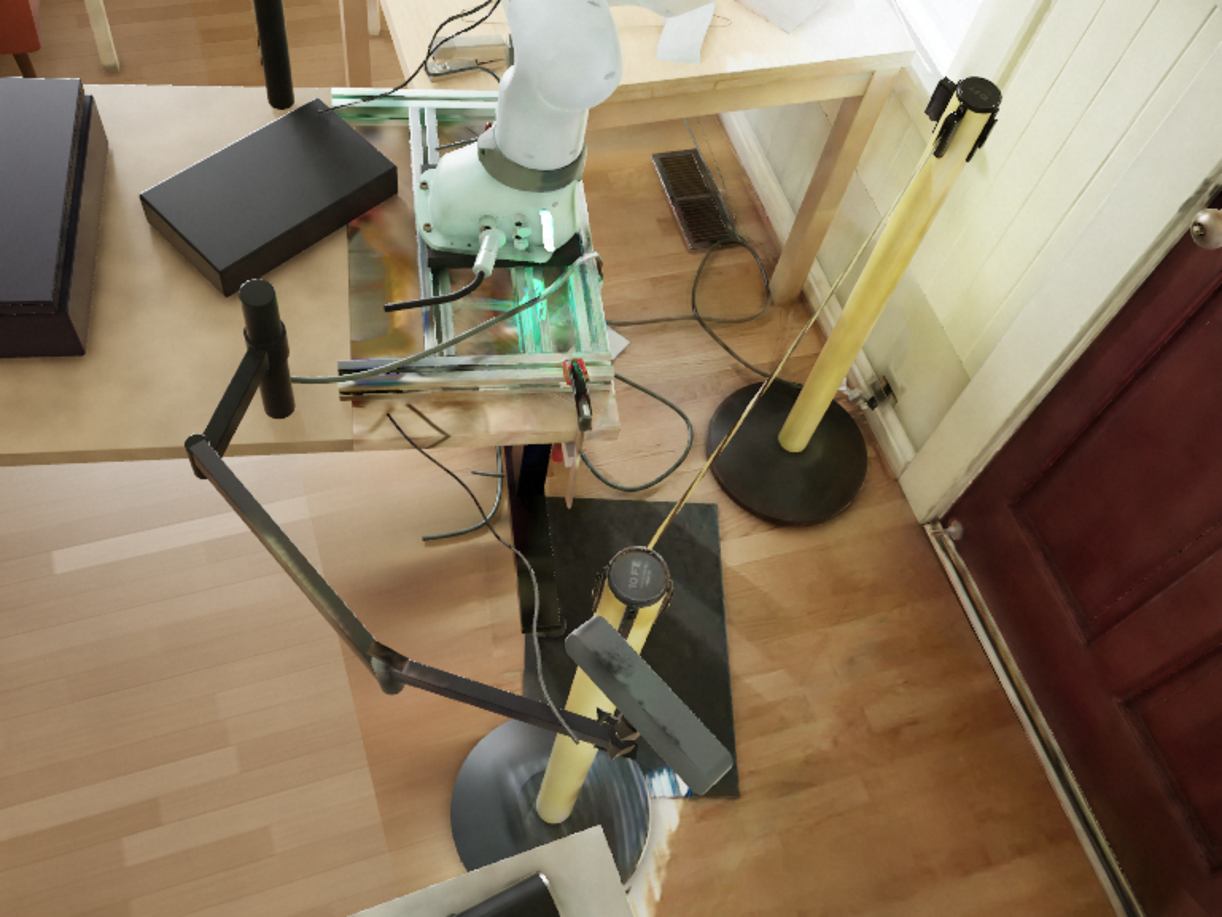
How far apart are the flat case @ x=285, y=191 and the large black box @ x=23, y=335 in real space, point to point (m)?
0.37m.
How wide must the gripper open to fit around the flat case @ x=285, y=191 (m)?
0.18m.
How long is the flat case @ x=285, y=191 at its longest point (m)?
0.30m.
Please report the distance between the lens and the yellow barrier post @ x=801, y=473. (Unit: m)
2.35m.
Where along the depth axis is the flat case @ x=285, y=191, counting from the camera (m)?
1.48m.
